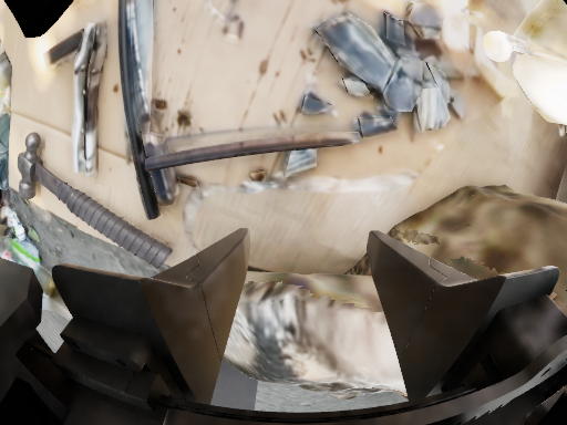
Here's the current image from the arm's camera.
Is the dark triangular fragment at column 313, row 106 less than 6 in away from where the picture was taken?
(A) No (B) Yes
A
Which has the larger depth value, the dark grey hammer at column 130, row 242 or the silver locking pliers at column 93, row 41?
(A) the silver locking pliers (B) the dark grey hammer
B
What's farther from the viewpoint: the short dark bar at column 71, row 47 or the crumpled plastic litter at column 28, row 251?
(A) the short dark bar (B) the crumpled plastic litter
B
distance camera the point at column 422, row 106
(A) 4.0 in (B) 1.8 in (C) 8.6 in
C
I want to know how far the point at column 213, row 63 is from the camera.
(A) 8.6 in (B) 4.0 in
A
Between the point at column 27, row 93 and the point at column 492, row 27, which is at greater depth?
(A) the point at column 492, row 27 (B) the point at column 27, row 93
B
